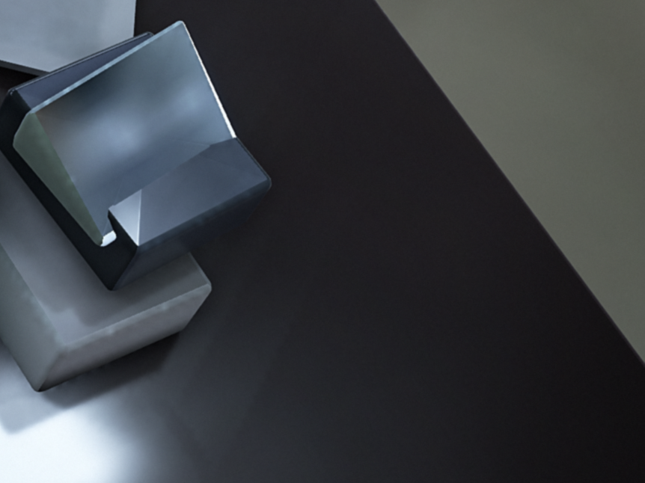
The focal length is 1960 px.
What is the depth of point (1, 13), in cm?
42.4
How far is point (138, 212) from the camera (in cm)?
37.0
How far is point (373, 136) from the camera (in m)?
0.454
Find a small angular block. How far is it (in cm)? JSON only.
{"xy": [78, 128], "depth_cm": 36.8}
